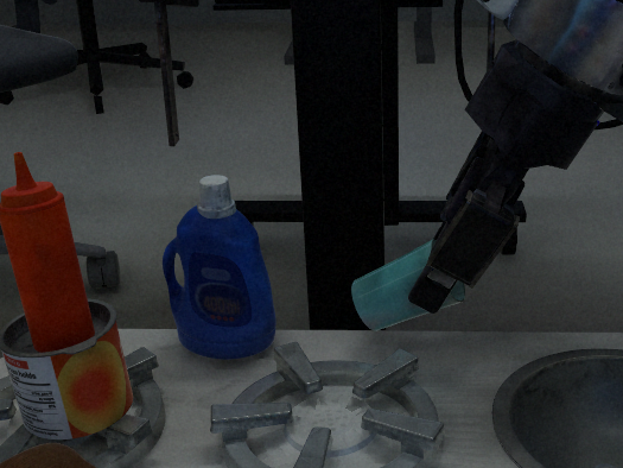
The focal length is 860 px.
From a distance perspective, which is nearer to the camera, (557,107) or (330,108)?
(557,107)

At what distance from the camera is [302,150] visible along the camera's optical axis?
0.828 meters

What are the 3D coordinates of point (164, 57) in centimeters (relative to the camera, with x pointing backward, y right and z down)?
(-70.2, -11.8, -14.1)

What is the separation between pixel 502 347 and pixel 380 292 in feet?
0.328

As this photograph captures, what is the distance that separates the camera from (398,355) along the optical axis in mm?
552

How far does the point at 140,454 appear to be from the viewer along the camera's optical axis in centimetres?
51.0

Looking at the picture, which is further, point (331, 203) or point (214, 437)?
point (331, 203)

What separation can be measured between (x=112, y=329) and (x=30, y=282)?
53 millimetres

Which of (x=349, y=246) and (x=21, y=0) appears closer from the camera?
(x=349, y=246)

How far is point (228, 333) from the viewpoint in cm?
59.4

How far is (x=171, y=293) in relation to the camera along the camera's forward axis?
612 mm

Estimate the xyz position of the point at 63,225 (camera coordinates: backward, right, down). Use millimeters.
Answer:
(-473, -134, -5)

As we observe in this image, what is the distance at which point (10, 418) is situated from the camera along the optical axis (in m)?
0.528

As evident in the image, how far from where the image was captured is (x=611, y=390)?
0.584m

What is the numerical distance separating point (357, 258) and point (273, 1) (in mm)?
438

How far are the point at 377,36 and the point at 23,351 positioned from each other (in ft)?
1.421

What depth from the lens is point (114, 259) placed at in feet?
5.444
